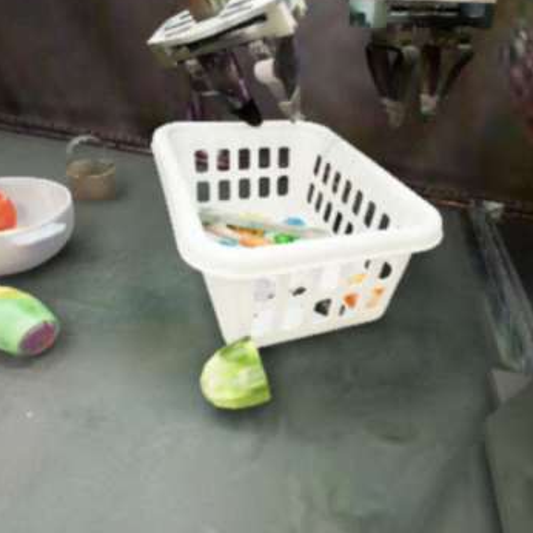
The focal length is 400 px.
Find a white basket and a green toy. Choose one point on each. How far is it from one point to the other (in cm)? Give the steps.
White basket: pixel (355, 250), depth ≈ 27.1 cm
Green toy: pixel (241, 372), depth ≈ 26.6 cm
Difference in the image plane ≈ 11.0 cm
Depth difference = 27.1 - 26.6 = 0.5 cm
Straight-line distance = sqrt(difference in the image plane^2 + depth difference^2) = sqrt(11.0^2 + 0.5^2) = 11.0 cm
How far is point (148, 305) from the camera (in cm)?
35.7
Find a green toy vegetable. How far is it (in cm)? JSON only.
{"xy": [6, 316], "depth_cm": 28.5}
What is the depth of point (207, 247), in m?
0.24
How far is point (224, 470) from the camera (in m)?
0.24
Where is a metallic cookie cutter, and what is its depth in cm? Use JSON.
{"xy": [97, 187], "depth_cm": 49.3}
